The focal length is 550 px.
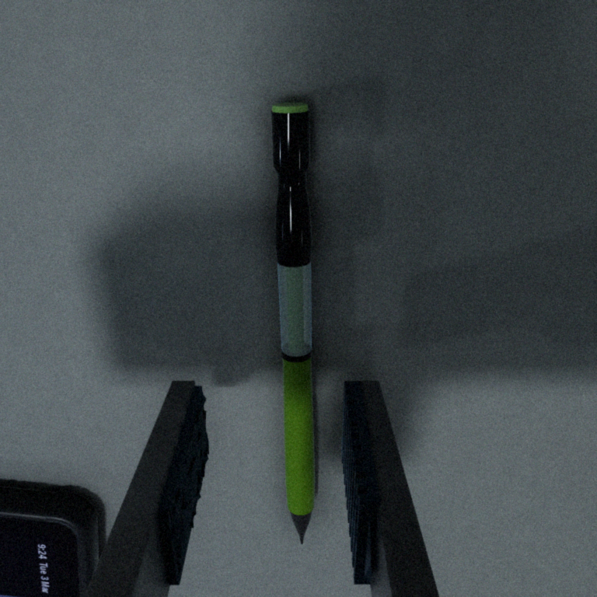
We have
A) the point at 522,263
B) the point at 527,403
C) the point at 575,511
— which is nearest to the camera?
the point at 522,263

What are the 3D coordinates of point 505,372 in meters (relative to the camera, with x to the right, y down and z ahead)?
(0.064, 0.023, 0.170)

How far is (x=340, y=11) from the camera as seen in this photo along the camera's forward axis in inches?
4.98

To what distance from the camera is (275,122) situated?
0.130 metres

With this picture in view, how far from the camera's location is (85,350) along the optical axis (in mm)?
168

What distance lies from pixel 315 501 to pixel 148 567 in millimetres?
104

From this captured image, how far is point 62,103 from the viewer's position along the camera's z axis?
136 mm

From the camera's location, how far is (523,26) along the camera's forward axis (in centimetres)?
12.8

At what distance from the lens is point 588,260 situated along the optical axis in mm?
153

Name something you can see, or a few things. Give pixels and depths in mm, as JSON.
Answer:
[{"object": "green writing utensil", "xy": [298, 308], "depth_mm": 151}]

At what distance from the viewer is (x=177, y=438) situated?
122 mm

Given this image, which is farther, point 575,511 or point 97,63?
point 575,511

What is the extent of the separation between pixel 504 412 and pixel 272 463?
79 mm

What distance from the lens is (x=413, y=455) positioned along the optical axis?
18.5 cm

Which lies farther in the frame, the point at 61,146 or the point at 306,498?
the point at 306,498

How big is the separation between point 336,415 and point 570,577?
12.0cm

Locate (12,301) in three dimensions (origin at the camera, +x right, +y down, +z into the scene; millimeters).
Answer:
(-84, 1, 160)

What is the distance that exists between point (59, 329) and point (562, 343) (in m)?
0.151
